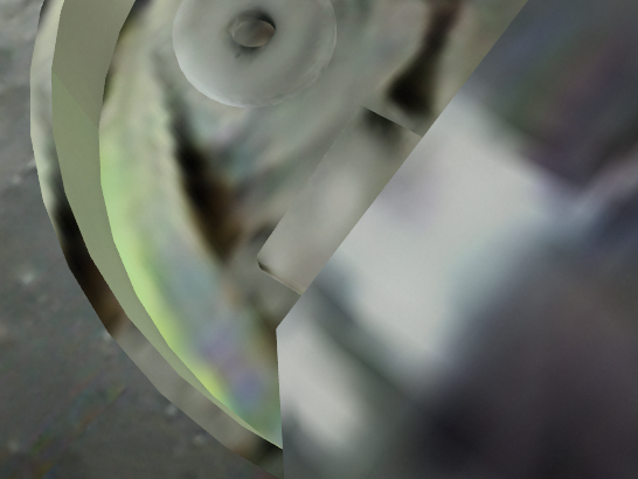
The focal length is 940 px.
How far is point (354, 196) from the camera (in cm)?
26.5
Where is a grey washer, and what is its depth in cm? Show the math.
Pixel: (286, 50)
Edges: (172, 33), (336, 33)
Size in the image = 336 - 172 = 164 px
True size ≈ 5.2 cm
Distance = focal length · true size / size in the image = 940 · 5.2 / 164 = 29.8 cm
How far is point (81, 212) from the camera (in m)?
0.254
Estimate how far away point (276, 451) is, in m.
0.215
